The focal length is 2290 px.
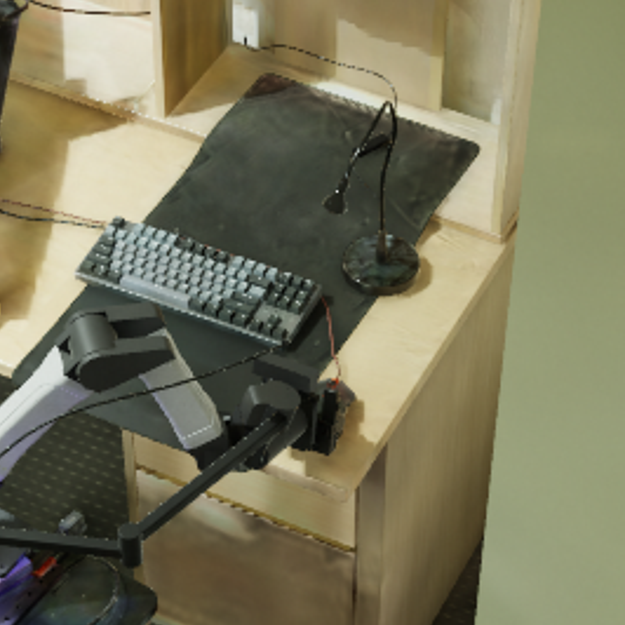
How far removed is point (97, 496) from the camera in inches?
165.46

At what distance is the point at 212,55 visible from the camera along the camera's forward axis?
384.9cm

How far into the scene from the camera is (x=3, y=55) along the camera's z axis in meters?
3.585

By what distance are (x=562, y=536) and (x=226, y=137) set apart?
1.413 m

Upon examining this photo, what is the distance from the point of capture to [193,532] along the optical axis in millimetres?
3726

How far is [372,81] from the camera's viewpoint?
380.4 centimetres

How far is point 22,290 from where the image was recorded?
11.431 ft

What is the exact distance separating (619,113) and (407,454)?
147.1 centimetres

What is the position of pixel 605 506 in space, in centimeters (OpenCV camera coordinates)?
(30.9, 20.4, 240.5)

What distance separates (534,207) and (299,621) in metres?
1.699

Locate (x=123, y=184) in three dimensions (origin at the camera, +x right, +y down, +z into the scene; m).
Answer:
(-0.301, -0.203, 3.665)

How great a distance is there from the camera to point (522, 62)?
3363 millimetres

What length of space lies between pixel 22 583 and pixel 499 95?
1.234m

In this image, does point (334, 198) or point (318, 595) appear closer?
point (334, 198)

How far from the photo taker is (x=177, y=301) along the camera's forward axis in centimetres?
343.1
